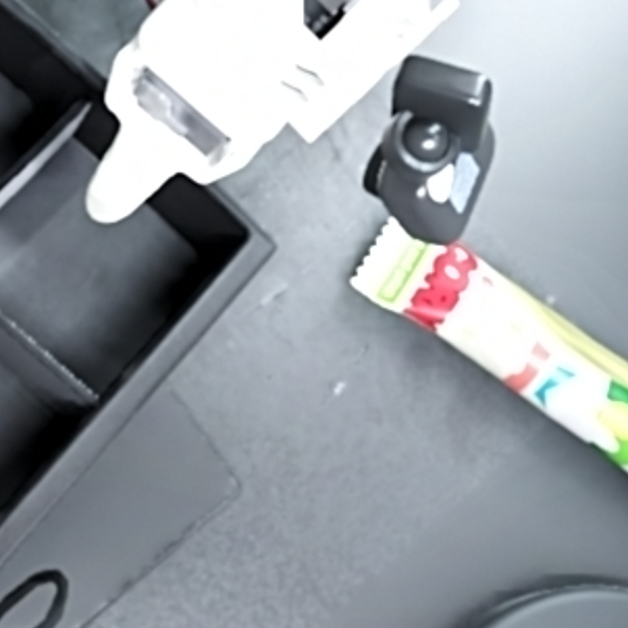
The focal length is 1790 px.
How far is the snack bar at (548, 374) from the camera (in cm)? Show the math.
Physical span ≈ 3.2 cm
Endpoints: (529, 401), (579, 331)
Apparent span = √((579 - 529)² + (401 - 331)²) = 86 px
Depth = focal length × physical span / apparent span = 1790 × 3.2 / 86 = 66.6 cm
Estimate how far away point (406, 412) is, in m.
0.648
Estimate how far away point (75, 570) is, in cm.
59.6
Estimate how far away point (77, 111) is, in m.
0.606
